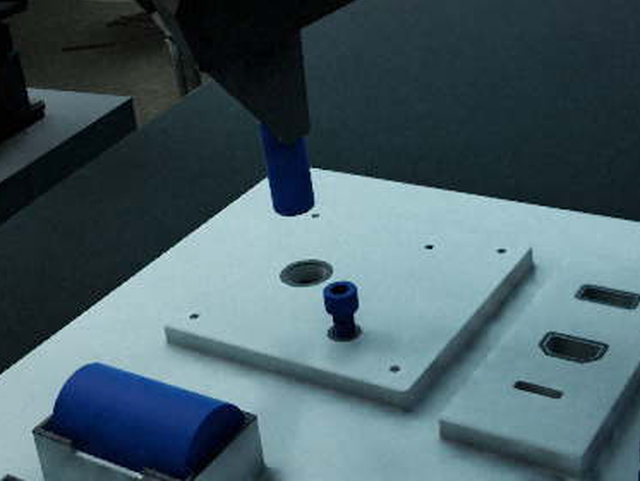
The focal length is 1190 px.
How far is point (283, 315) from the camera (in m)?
0.464
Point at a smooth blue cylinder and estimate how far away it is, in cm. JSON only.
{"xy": [295, 186], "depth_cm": 44.1}
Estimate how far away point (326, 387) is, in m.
0.429
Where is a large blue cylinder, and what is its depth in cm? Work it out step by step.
Position in the image: (98, 420)
Edge pixels: (131, 470), (158, 381)
Apparent size = √((158 - 131)² + (470 - 381)²) = 93 px
Actual size ≈ 2.9 cm
Distance from the camera = focal length · actual size / apparent size = 1190 · 2.9 / 93 = 37.1 cm
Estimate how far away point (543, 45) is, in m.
0.749
